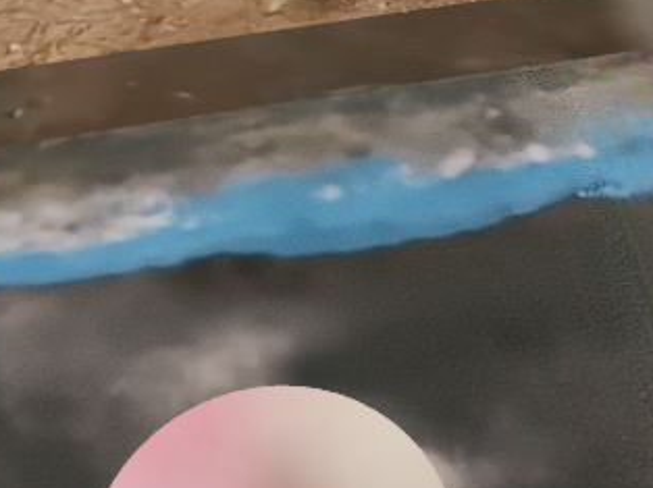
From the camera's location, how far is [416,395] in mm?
196

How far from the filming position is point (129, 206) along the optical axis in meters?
0.246

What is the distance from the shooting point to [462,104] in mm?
281

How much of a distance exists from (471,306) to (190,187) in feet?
0.321

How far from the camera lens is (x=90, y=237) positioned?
9.31 inches

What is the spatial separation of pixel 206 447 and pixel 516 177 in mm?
165

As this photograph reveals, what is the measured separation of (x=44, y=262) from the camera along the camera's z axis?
9.04 inches

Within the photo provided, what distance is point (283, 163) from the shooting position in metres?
0.260

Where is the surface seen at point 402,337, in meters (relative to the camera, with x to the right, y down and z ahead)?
(0.021, 0.025, 0.209)

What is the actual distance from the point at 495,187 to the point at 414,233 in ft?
0.112

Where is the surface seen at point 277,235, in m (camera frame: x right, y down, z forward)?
(-0.015, -0.002, 0.236)

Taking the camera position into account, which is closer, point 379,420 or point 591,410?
point 379,420

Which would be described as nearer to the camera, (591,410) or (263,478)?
(263,478)

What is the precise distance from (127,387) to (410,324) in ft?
0.253

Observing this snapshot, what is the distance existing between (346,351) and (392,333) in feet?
0.046

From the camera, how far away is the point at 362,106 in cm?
28.0

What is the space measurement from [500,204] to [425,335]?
0.191ft

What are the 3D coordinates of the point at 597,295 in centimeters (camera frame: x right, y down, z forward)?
(7.7, 1.5, 21.8)

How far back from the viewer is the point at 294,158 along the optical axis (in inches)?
10.28

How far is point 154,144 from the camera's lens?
0.267 meters
